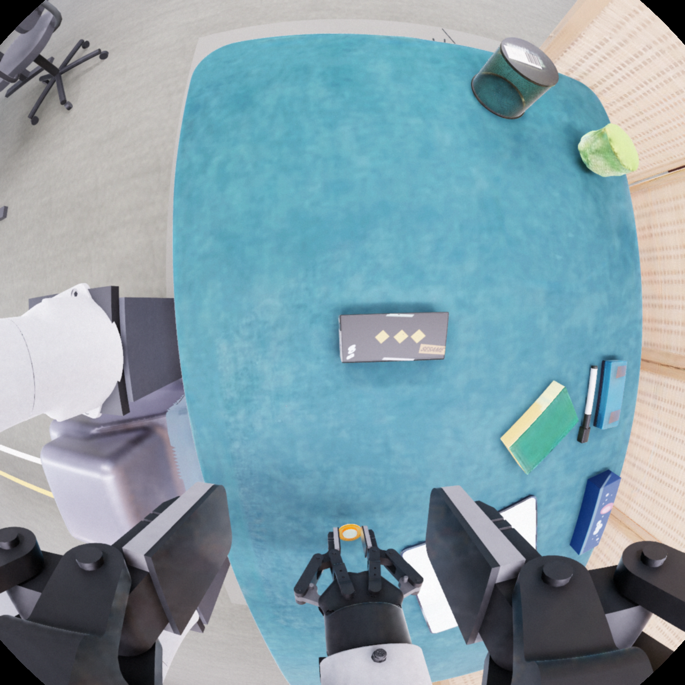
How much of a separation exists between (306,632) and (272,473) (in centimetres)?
38.6

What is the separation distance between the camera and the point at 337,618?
0.637 feet

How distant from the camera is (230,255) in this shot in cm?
33.1

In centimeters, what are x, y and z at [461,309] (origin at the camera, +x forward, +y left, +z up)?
(34.4, -13.8, 3.9)

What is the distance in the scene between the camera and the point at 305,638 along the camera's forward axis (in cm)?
41.2

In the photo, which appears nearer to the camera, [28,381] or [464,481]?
[28,381]

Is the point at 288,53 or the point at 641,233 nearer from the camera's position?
the point at 288,53

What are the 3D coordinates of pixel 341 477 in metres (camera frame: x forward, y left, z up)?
(0.366, 0.002, -0.169)

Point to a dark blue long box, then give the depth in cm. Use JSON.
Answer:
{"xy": [591, 534], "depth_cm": 35.7}

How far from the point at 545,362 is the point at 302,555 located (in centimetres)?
43.6

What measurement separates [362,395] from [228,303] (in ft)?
0.611

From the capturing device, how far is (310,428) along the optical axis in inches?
14.06

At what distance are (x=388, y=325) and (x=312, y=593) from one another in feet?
0.936

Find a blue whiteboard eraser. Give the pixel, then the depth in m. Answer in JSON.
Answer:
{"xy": [612, 384], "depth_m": 0.338}

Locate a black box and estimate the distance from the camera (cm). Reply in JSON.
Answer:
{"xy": [419, 341], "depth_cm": 31.3}

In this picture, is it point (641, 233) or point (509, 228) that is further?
point (641, 233)

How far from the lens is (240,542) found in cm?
37.7

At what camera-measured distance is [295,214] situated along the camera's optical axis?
328 millimetres

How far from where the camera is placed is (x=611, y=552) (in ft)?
1.834

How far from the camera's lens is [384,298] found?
341mm
